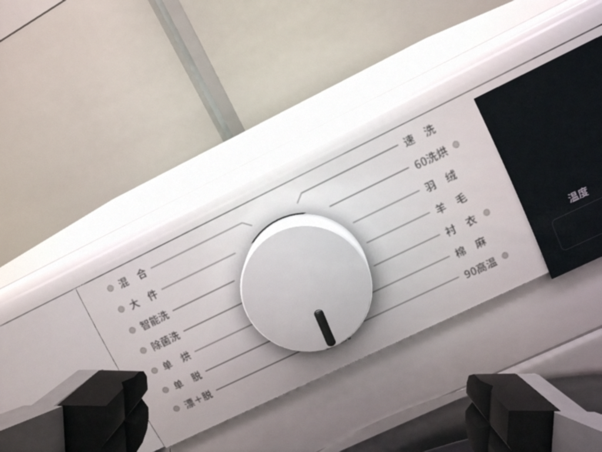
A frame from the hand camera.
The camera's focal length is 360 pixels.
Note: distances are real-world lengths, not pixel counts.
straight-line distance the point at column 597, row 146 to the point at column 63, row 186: 34.3 inches
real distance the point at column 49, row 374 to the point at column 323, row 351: 5.0 inches
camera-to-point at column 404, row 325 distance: 6.3 inches
